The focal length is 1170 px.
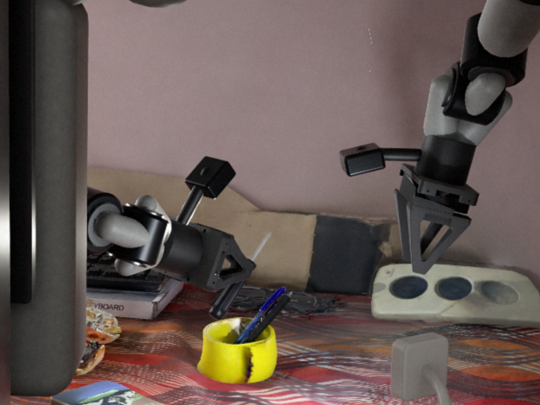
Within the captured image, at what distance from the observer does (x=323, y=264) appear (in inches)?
67.23

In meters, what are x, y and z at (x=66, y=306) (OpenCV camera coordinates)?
(-0.144, 0.074, 0.828)

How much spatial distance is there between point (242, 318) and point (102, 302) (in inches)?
9.49

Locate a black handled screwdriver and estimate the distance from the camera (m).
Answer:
[229,296], 1.358 m

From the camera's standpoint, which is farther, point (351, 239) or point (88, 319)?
point (351, 239)

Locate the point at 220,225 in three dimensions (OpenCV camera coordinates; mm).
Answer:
(-73, 34, 1735)

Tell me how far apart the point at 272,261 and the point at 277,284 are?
35 mm

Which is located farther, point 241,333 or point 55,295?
point 241,333

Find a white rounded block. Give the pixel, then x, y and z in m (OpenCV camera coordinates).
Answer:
(397, 294), at (0.175, 0.126, 1.609)

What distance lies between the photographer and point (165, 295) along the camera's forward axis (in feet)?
5.22

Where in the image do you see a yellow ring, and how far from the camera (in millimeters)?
[214,355], 1342 millimeters

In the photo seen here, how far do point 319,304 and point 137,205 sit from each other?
465 millimetres

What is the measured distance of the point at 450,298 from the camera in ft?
5.25

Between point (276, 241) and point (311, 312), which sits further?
point (276, 241)

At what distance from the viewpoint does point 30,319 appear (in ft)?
2.69

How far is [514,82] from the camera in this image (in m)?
1.16

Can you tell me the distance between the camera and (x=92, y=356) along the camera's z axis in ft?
4.58

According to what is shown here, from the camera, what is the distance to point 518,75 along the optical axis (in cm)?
114.4

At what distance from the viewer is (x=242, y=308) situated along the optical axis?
1.59 metres

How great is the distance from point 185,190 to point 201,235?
0.46m
